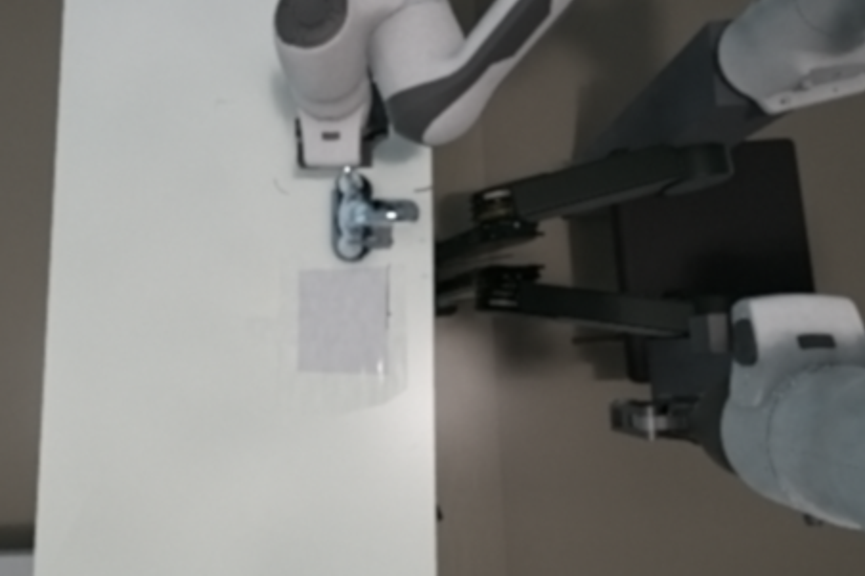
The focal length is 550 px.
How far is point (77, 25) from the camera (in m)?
0.915
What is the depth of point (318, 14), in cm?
48.5
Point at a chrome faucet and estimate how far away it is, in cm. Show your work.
Position in the image: (364, 215)
Opposite edges: (344, 262), (377, 199)
Size in pixels = √((377 - 344)² + (262 - 199)²) = 71 px
Physical size ≈ 11.1 cm
Depth = focal length · physical size / size in pixels = 550 · 11.1 / 71 = 86.0 cm
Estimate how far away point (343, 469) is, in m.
0.830
